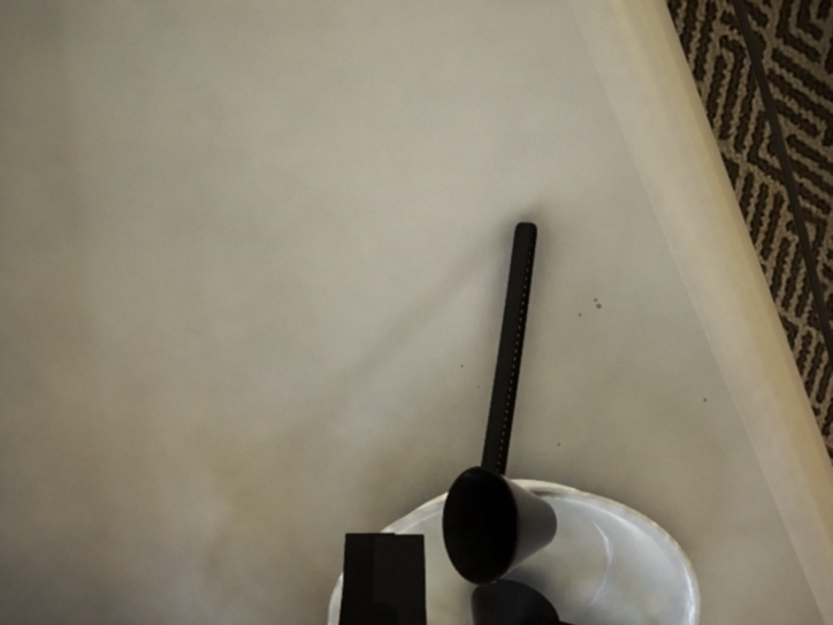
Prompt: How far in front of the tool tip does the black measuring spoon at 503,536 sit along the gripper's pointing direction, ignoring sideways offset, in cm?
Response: 15cm

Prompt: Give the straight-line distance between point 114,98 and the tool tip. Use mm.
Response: 196mm

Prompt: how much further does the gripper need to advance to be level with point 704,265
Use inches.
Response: 7in

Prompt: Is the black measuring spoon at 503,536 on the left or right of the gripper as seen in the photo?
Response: right

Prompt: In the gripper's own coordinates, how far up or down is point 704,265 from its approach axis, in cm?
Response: 4cm down

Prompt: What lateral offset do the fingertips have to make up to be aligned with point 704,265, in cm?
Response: 10cm right

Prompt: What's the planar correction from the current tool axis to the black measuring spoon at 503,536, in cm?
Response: 4cm right and 12cm down

